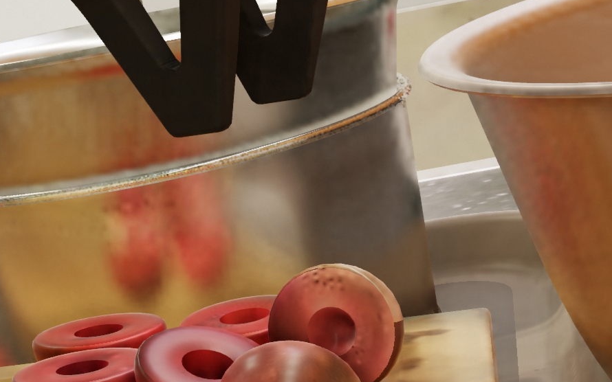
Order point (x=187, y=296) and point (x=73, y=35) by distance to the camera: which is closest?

point (x=187, y=296)

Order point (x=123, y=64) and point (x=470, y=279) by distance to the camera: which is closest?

point (x=123, y=64)

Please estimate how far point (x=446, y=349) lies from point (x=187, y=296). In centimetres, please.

8.5

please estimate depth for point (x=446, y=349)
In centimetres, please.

61.6

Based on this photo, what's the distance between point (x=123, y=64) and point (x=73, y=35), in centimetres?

32.9

